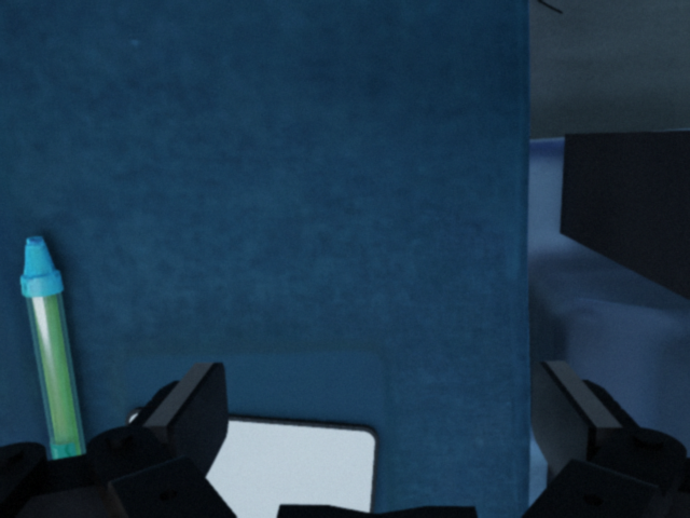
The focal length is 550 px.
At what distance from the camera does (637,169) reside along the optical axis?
21.74 inches

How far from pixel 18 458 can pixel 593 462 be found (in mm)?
102

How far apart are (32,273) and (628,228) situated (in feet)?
1.852

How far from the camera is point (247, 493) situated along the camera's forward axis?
1.613ft

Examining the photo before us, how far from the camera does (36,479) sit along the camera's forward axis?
0.098 metres

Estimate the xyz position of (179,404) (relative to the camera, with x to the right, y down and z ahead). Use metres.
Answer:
(-0.037, 0.032, 0.122)

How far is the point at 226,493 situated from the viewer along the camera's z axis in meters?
0.493

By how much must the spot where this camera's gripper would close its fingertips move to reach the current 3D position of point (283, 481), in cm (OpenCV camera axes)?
(-6.4, 16.2, 33.4)

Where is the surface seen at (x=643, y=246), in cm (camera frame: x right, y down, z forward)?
(29.5, -1.2, 54.4)

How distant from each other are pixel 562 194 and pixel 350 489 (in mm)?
517

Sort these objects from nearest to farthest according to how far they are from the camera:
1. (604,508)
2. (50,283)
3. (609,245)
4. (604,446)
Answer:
(604,508)
(604,446)
(50,283)
(609,245)

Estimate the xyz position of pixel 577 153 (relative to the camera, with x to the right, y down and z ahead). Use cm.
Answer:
(30.4, -13.8, 72.0)

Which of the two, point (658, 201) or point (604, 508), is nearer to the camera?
point (604, 508)

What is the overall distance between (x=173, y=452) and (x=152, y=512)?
38mm

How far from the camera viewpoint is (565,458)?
0.396 ft

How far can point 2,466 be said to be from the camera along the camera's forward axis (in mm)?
98

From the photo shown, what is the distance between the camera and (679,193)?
47.6 centimetres

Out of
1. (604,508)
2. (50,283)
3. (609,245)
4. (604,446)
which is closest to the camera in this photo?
(604,508)

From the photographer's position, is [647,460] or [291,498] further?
[291,498]

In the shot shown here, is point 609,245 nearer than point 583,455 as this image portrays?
No

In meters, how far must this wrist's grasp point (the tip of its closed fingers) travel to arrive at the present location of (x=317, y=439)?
0.347

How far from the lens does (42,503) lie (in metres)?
0.098

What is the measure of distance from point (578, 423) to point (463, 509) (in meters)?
0.040

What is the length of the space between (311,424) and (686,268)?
34.7 centimetres

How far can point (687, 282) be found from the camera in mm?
466

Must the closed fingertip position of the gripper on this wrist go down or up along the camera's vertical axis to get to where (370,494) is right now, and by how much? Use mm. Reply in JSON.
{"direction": "down", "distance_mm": 172}

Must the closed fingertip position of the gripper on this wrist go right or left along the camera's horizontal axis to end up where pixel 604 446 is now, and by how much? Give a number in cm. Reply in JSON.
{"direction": "right", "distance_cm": 3.8}
